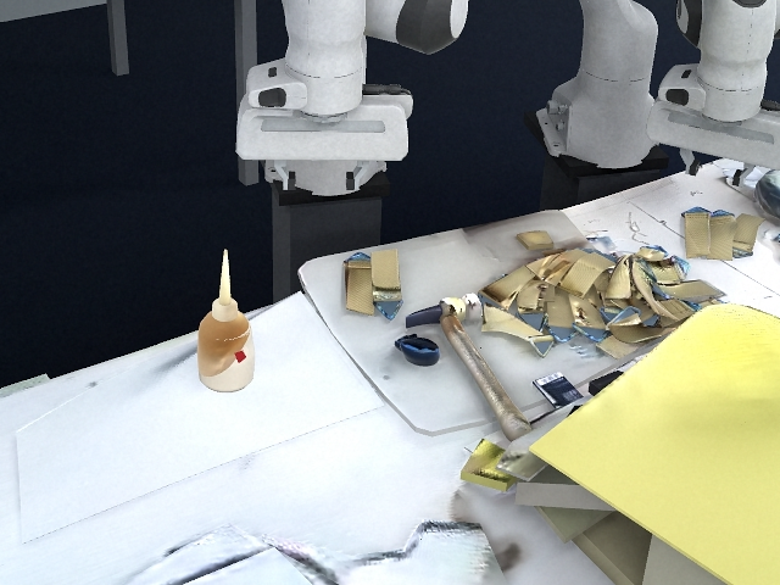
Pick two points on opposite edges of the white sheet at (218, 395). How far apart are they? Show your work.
Physical size ≈ 41.8 cm
Edge pixels: (18, 472), (342, 348)
Size in the image = √((342 − 18)² + (472 − 348)²) = 347 px
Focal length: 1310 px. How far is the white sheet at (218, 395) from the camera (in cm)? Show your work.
Distance from the camera = focal length × physical size / size in the image = 1310 × 41.8 / 347 = 157.8 cm
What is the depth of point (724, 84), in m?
1.665
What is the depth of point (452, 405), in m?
1.536
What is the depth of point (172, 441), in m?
1.467
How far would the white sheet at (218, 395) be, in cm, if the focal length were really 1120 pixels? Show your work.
Distance from the camera = focal length × physical size / size in the image = 1120 × 41.8 / 347 = 134.9 cm
